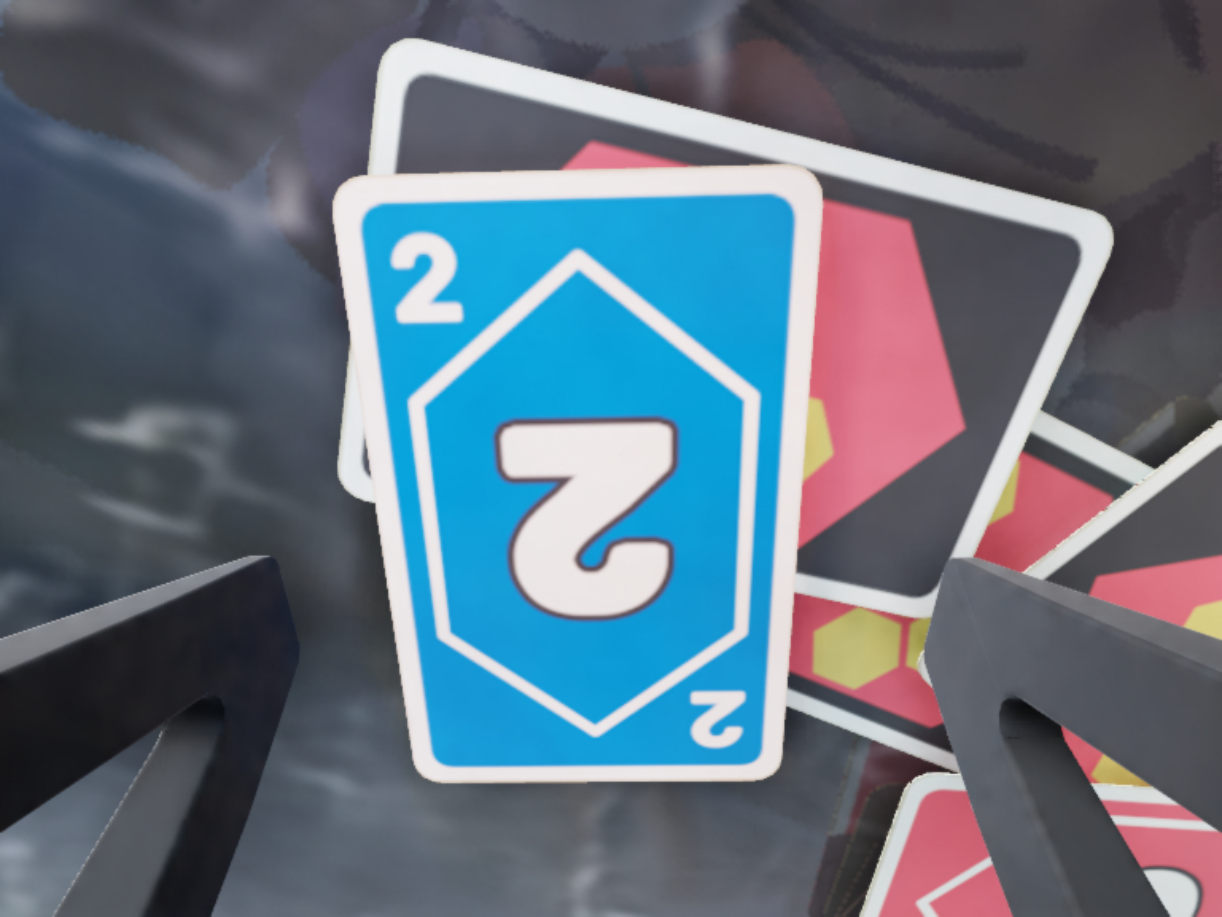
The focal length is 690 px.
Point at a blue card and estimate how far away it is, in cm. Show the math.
Pixel: (605, 344)
Opposite edges: (372, 482), (803, 471)
Size in pixels = sqrt((803 - 372)^2 + (482 - 471)^2) = 431 px
Actual size: about 5.6 cm
Distance = focal length * actual size / size in pixels = 690 * 5.6 / 431 = 9.0 cm
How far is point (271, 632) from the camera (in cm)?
7.2
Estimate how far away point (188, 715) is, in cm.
6.4
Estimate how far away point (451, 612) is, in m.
0.10
